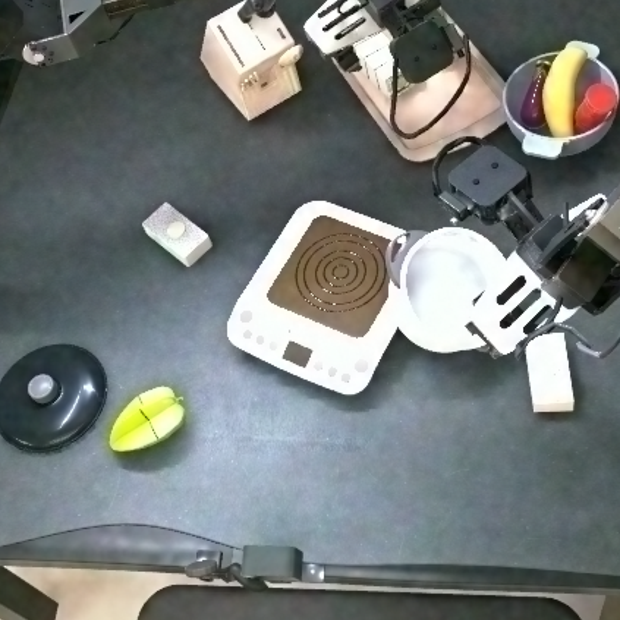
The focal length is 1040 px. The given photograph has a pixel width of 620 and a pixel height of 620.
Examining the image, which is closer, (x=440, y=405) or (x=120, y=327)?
(x=440, y=405)

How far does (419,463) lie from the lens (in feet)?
3.115

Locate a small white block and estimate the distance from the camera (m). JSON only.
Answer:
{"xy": [183, 230], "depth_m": 1.094}

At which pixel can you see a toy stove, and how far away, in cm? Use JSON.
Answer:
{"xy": [320, 252], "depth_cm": 103.7}

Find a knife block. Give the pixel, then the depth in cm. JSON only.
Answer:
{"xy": [224, 44], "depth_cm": 108.0}

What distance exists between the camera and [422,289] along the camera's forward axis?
39.27 inches

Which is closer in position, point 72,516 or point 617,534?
point 617,534

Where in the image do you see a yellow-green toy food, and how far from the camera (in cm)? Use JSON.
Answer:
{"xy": [160, 406], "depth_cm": 97.5}

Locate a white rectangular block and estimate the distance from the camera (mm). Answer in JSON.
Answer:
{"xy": [551, 368], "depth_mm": 947}

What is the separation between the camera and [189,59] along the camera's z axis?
1246mm

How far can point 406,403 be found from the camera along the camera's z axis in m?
0.980

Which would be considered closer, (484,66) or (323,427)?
(323,427)

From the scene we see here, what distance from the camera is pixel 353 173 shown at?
3.681ft

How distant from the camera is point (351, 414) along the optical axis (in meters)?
0.985

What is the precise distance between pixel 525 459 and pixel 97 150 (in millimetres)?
603

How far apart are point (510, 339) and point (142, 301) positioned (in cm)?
45.1

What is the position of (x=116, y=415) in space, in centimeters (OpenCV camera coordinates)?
(-18.8, 10.2, 102.6)

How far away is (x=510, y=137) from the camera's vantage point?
3.646 feet

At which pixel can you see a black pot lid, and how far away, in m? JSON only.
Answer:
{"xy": [71, 389], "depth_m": 1.033}

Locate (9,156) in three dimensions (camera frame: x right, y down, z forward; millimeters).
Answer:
(-349, -179, 1215)

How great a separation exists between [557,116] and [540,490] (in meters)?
0.386

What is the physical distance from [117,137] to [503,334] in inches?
23.85

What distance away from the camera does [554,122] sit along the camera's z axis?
1.057 m
